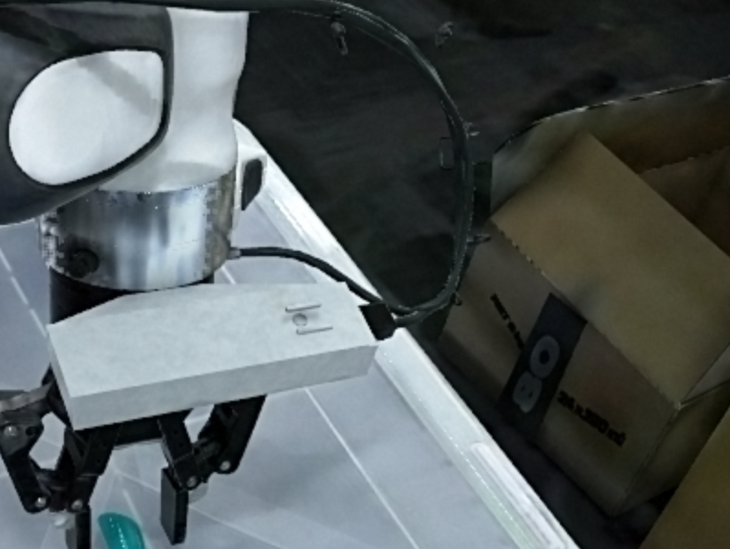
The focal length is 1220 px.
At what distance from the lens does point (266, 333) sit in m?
0.496

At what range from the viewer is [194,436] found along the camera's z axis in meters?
0.730

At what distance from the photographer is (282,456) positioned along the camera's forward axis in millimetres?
733

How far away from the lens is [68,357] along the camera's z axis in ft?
1.516

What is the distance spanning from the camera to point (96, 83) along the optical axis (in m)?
0.416

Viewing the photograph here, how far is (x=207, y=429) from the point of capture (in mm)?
634

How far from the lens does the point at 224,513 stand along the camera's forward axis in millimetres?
695

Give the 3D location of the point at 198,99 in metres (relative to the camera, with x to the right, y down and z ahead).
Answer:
(-0.066, -0.069, 0.484)

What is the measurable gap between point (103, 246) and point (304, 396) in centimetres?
29.2

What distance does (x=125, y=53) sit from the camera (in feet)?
1.384

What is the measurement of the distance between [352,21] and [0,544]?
14.69 inches

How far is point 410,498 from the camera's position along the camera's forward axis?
0.725 m

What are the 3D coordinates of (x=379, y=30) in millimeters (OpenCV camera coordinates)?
(5, -85, 434)

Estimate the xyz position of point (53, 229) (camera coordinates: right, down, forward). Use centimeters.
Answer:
(-13.1, -1.9, 51.0)
